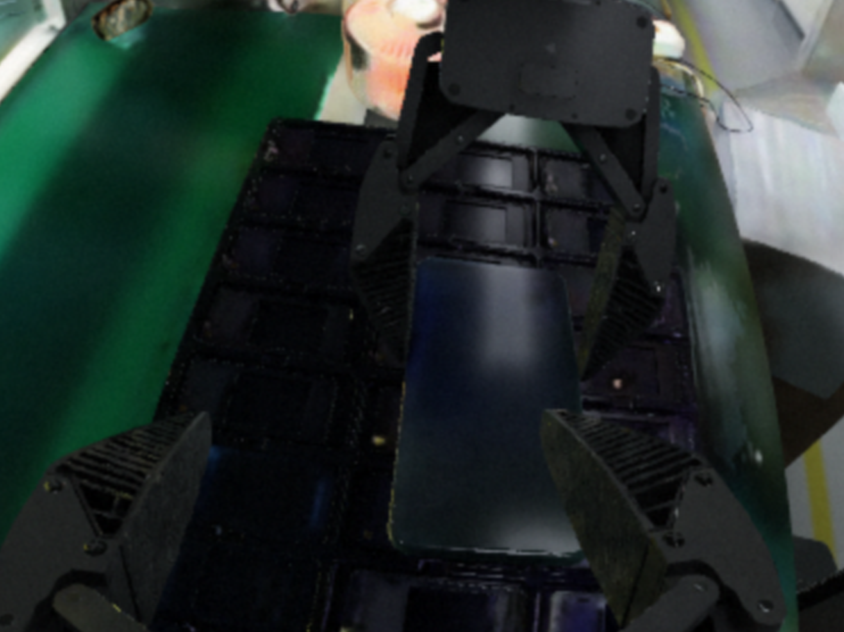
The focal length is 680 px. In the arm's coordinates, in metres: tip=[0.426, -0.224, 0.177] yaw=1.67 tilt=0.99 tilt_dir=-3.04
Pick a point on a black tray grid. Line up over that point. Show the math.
Black tray grid: pixel (319, 494)
Going straight down, the gripper lands at: (363, 575)
Error right in the picture ≈ -0.028 m
Error up in the picture ≈ 0.055 m
Picture right, in the arm's axes = (cos(yaw), sin(yaw)) = (cos(1.67), sin(1.67)) = (-0.099, 0.995)
Picture up, in the arm's axes = (-sin(yaw), cos(yaw)) = (-0.995, -0.099)
Move = error right × picture right + error up × picture up = -0.028 × (-0.099, 0.995) + 0.055 × (-0.995, -0.099) = (-0.052, -0.033) m
New position = tip + move = (0.426, -0.224) + (-0.052, -0.033) = (0.374, -0.257) m
Length of the move = √((-0.052)² + (-0.033)²) = 0.062 m
Lined up to begin with (within 0.02 m)? 0.062 ≥ 0.02, so no
